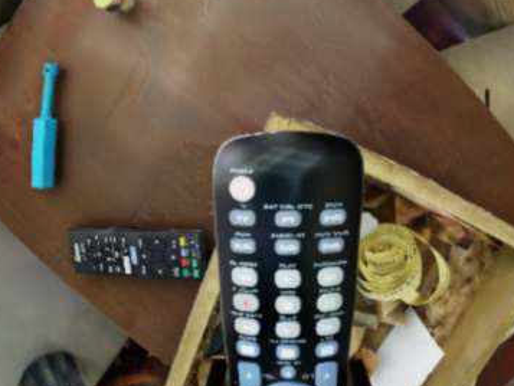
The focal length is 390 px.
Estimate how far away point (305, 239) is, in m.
0.121
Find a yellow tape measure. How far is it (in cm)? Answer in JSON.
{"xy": [383, 264], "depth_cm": 29.3}
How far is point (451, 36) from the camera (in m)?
0.418
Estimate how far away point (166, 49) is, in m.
0.281
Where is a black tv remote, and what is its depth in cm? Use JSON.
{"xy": [307, 215], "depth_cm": 11.9}
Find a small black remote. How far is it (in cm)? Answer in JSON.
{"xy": [131, 242], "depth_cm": 31.1}
